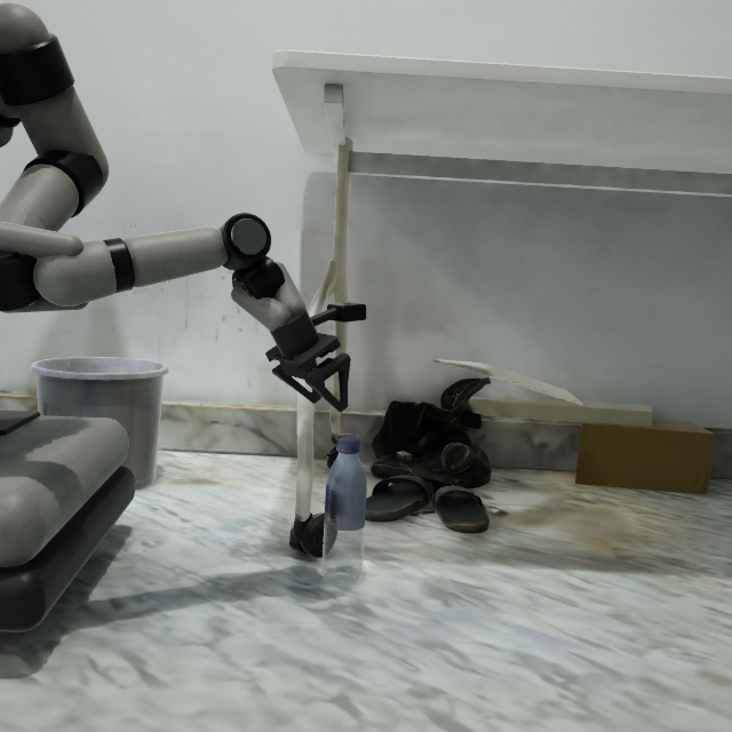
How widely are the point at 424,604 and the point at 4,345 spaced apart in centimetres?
128.9

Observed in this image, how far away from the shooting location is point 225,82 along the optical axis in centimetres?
177.6

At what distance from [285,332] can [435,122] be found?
0.573 metres

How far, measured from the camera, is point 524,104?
3.859ft

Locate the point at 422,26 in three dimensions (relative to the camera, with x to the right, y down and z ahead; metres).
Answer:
(0.131, -0.786, 1.768)

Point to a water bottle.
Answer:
(343, 470)

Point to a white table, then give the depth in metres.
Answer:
(556, 125), 1.315 metres

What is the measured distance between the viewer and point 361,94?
116.9 centimetres

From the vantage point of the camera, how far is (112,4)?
1751 millimetres

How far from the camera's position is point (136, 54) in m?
1.765

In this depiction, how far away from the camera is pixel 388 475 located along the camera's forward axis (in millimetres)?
1700

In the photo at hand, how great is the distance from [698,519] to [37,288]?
1.302m

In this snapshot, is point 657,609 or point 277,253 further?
point 277,253

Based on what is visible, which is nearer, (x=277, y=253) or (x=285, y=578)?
(x=285, y=578)

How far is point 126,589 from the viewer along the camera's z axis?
3.480ft

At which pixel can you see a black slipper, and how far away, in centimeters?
[381,506], 146.2 centimeters

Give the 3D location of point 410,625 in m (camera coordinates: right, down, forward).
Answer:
(0.058, 0.340, 1.002)

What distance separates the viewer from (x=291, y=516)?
55.71 inches

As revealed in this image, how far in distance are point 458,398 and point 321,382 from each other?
2.682 feet

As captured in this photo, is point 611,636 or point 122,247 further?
point 611,636
